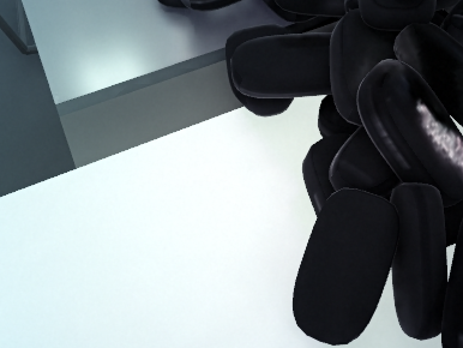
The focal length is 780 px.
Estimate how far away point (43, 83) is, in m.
1.93
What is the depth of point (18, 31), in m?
2.03
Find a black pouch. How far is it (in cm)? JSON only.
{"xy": [361, 267], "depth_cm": 71.6}
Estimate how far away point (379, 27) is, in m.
0.80
